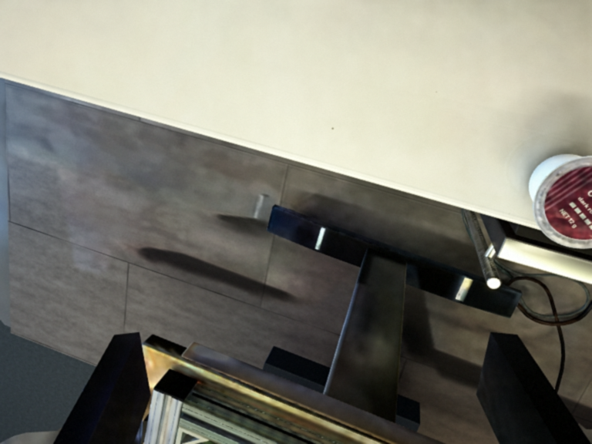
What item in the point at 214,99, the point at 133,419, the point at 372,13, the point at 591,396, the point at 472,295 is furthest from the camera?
the point at 591,396

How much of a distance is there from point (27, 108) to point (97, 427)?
1.571 metres

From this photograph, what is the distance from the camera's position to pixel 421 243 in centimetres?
120.2

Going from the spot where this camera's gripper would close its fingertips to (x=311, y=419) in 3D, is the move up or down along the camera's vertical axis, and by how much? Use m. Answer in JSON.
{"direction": "down", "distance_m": 0.205}

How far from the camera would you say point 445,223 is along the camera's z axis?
1169 mm

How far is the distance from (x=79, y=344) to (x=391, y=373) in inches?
53.20

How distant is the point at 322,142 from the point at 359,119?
3.0 cm

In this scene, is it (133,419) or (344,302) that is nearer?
(133,419)

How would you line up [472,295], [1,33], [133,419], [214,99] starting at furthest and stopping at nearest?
[472,295] > [1,33] > [214,99] > [133,419]

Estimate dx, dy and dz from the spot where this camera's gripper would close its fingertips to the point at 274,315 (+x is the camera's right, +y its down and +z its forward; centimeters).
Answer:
(-7.1, 25.8, 126.6)

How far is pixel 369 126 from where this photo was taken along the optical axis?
298 millimetres

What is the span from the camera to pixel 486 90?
274 millimetres

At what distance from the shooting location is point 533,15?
25.6 cm

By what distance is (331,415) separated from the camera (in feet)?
1.768

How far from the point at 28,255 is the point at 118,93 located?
149.3 cm

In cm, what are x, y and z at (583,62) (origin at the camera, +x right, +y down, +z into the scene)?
(16.4, -9.1, 25.7)

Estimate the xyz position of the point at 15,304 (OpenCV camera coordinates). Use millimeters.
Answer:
(-1041, 304, 1669)

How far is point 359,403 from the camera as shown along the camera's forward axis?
2.054 feet

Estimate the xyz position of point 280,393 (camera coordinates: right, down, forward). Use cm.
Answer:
(-1.8, 21.0, 55.1)

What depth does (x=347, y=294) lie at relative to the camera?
130.6 centimetres

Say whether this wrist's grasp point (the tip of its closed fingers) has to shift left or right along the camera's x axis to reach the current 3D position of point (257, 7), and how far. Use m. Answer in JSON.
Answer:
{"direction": "left", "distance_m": 0.031}

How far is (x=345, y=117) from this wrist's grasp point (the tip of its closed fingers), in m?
0.203

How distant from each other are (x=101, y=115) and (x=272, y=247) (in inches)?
25.09

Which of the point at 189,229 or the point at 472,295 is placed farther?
the point at 189,229

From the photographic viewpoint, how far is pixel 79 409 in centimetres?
8.9

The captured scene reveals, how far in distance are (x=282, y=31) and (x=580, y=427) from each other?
272 millimetres
